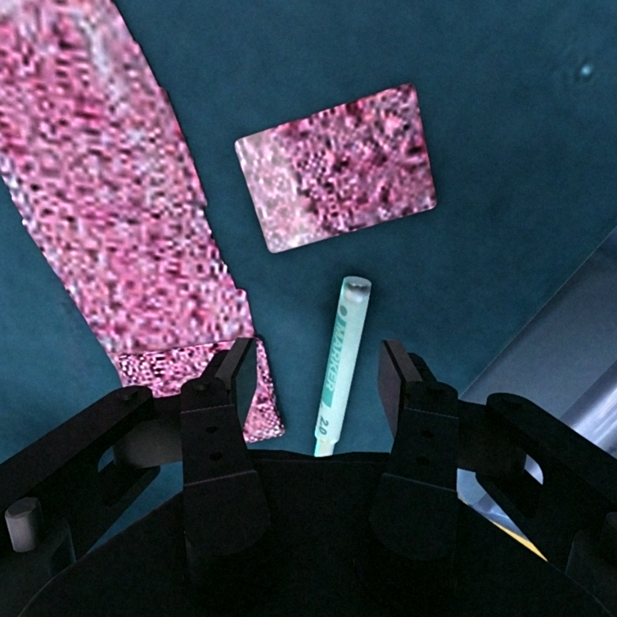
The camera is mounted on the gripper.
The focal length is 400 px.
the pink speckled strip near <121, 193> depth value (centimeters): 20
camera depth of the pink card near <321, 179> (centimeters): 20
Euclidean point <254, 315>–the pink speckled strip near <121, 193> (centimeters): 9
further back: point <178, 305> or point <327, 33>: point <178, 305>
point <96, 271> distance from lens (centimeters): 22
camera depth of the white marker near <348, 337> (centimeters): 21
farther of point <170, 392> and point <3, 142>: point <170, 392>
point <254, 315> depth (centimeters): 23
